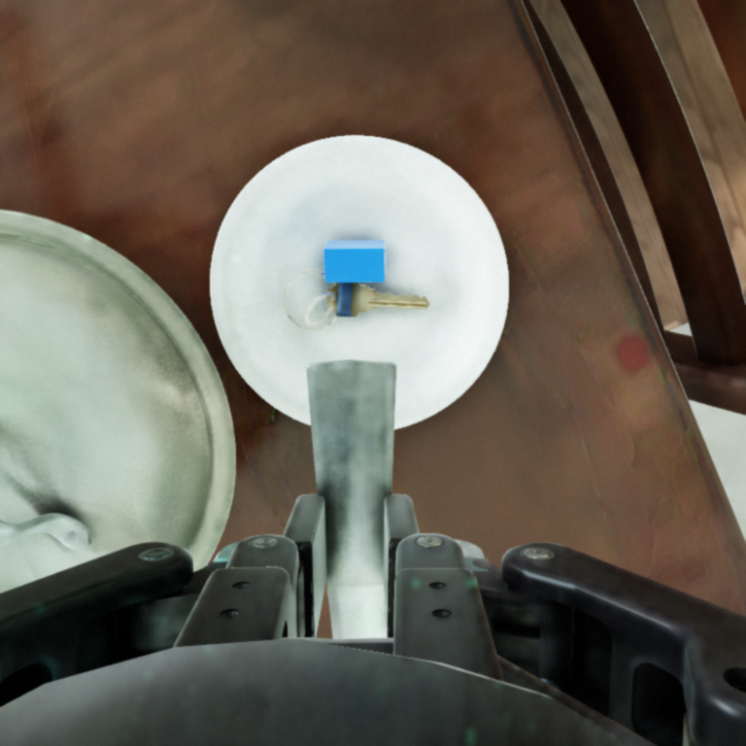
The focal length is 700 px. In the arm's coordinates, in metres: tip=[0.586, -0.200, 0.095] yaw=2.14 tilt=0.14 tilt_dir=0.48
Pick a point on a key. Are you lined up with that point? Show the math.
Key: at (345, 296)
Where the gripper would land: (368, 363)
Error right in the image ≈ -0.011 m
Error up in the image ≈ 0.034 m
Image right, in the arm's axes = (cos(yaw), sin(yaw)) = (cos(2.14), sin(2.14)) = (-0.539, 0.842)
Image up, in the arm's axes = (-sin(yaw), cos(yaw)) = (-0.842, -0.539)
Move = error right × image right + error up × image up = -0.011 × (-0.539, 0.842) + 0.034 × (-0.842, -0.539) = (-0.023, -0.028) m
New position = tip + move = (0.586, -0.200) + (-0.023, -0.028) = (0.563, -0.228) m
Distance to move = √((-0.023)² + (-0.028)²) = 0.036 m
Lined up (within 0.02 m)? 0.036 ≥ 0.02, so no
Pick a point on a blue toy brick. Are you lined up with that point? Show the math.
Blue toy brick: at (365, 269)
Where the gripper would land: (368, 363)
Error right in the image ≈ -0.001 m
Error up in the image ≈ 0.049 m
Image right, in the arm's axes = (cos(yaw), sin(yaw)) = (cos(2.14), sin(2.14)) = (-0.539, 0.842)
Image up, in the arm's axes = (-sin(yaw), cos(yaw)) = (-0.842, -0.539)
Move = error right × image right + error up × image up = -0.001 × (-0.539, 0.842) + 0.049 × (-0.842, -0.539) = (-0.041, -0.027) m
New position = tip + move = (0.586, -0.200) + (-0.041, -0.027) = (0.545, -0.227) m
Distance to move = √((-0.041)² + (-0.027)²) = 0.049 m
Lined up (within 0.02 m)? 0.049 ≥ 0.02, so no
